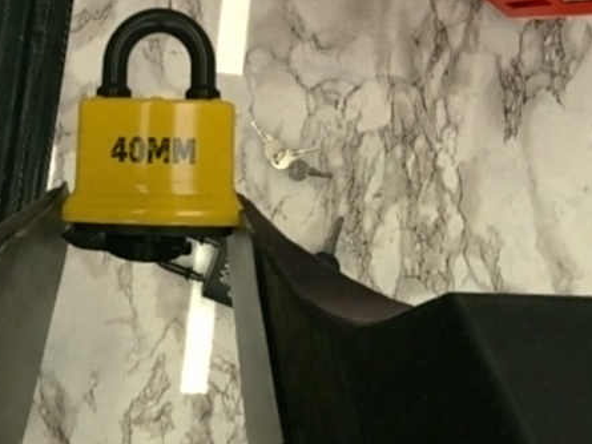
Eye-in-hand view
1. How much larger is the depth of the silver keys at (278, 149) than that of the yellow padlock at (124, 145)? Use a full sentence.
The depth of the silver keys at (278, 149) exceeds that of the yellow padlock at (124, 145) by 28.1cm.
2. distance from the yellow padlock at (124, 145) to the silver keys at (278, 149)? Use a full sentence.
A straight line from the yellow padlock at (124, 145) to the silver keys at (278, 149) would be 28.6cm long.
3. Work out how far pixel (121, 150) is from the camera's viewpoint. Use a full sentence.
Measured from the camera, pixel (121, 150) is 11.8cm away.
